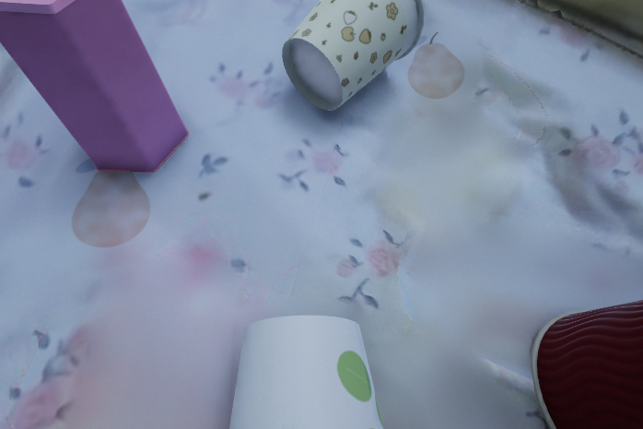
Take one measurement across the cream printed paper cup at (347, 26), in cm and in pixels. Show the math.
Physical size ≈ 6.1 cm
Opposite edges: (317, 3), (394, 61)
Size in pixels = √((394 - 317)² + (61 - 3)²) = 96 px
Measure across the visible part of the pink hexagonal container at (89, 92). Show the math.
Physical size ≈ 5.3 cm
Opposite edges: (30, 81), (133, 23)
Size in pixels = √((133 - 30)² + (81 - 23)²) = 118 px
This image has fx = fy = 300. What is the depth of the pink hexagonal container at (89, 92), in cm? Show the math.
Depth = focal length · physical size / size in pixels = 300 · 5.3 / 118 = 13.5 cm
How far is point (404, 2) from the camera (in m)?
0.18
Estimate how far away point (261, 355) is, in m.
0.11
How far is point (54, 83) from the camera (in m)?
0.14
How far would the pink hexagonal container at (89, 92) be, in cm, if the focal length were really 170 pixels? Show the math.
Depth = focal length · physical size / size in pixels = 170 · 5.3 / 118 = 7.6 cm
